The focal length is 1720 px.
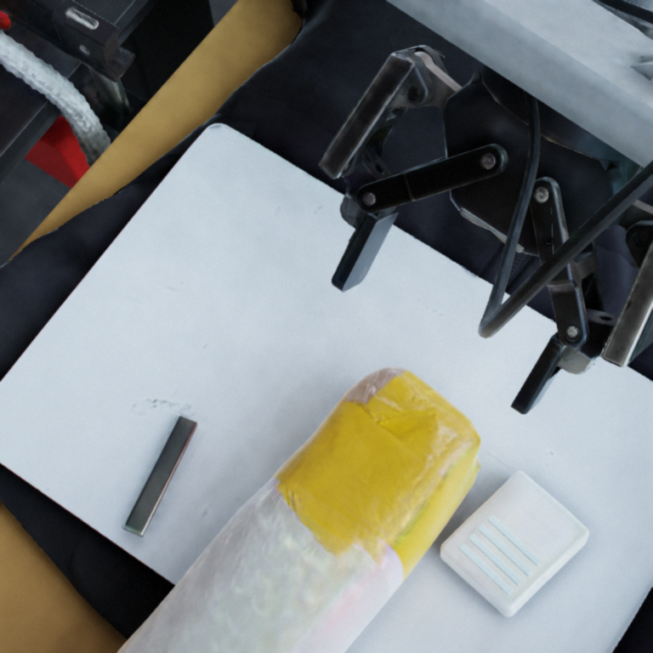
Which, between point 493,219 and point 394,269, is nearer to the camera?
point 493,219

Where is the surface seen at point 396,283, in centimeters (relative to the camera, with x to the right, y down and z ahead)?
(3.3, -2.0, 81.6)

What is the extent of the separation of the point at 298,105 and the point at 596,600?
0.910 ft

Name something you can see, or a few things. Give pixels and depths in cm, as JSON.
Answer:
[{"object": "yellow-ended long tube", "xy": [366, 456], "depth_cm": 72.2}, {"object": "small dark bar", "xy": [136, 525], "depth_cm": 77.2}]

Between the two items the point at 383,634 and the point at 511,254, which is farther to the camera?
the point at 383,634

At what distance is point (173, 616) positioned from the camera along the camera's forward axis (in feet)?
2.31

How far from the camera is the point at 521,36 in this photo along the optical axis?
567mm

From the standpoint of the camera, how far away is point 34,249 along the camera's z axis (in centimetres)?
84.6

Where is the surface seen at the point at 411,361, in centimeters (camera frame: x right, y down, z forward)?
(3.9, 1.6, 80.0)

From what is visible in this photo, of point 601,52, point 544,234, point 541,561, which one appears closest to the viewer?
point 601,52

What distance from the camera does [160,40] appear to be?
113.1cm

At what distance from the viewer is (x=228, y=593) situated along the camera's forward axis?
703 mm

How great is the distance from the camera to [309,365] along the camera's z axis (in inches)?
31.57

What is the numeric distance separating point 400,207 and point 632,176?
19.1cm

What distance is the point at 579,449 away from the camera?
780 millimetres

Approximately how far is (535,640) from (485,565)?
0.04 m

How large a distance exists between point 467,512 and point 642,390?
9.9 centimetres

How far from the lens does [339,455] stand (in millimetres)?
723
